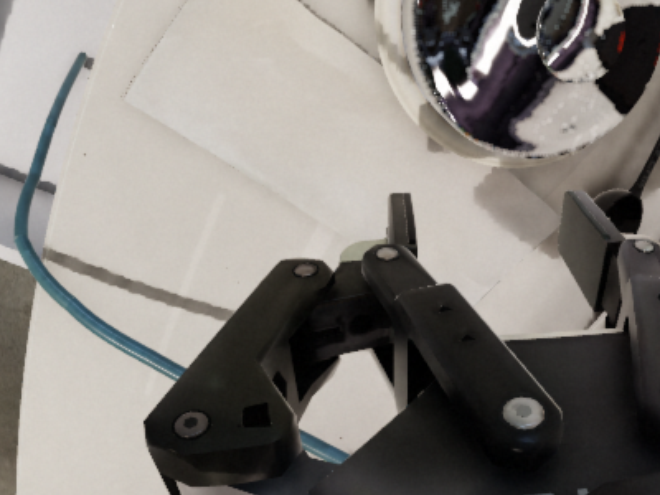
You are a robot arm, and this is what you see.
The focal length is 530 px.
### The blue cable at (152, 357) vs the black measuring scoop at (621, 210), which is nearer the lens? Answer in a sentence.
Measured from the camera, the closer of the blue cable at (152, 357) and the black measuring scoop at (621, 210) is the blue cable.

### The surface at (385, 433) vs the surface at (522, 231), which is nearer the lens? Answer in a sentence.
Measured from the camera, the closer of the surface at (385, 433) and the surface at (522, 231) is the surface at (385, 433).

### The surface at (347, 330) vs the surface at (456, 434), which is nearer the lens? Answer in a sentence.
Measured from the camera, the closer of the surface at (347, 330) and the surface at (456, 434) is the surface at (456, 434).

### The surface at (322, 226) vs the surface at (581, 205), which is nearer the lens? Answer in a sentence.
Measured from the camera, the closer of the surface at (322, 226) and the surface at (581, 205) is the surface at (581, 205).

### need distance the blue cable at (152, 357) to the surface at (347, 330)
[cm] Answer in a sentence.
Measured in 3D, the distance from the blue cable at (152, 357) to the surface at (347, 330) is 15.9 centimetres.

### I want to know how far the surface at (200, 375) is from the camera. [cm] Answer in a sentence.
From the viewpoint of this photo, the surface at (200, 375) is 8.6 centimetres away.

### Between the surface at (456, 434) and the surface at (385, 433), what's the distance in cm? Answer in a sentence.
A straight line from the surface at (456, 434) to the surface at (385, 433) would be 1.1 centimetres long.

